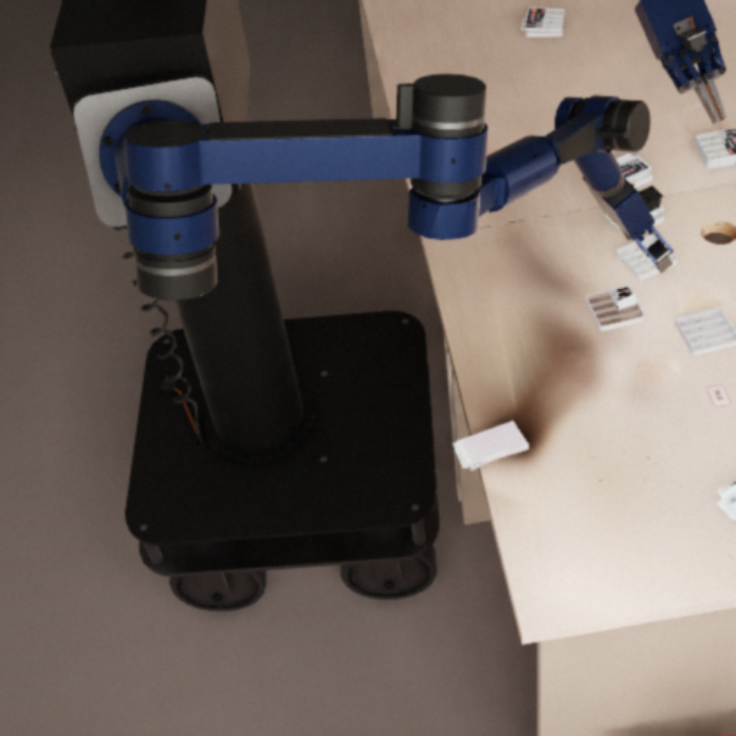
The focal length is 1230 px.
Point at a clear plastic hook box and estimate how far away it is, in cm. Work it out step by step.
Position in the image: (623, 312)
Edges: (592, 314), (640, 302)
Apparent size = √((640 − 592)² + (314 − 302)²) = 49 px
True size ≈ 7.3 cm
Depth = focal length × true size / apparent size = 1230 × 7.3 / 49 = 183.2 cm
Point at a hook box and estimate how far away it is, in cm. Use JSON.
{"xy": [713, 143], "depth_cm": 196.0}
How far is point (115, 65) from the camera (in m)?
1.451
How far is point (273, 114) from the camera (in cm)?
340.3
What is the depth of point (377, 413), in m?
2.158
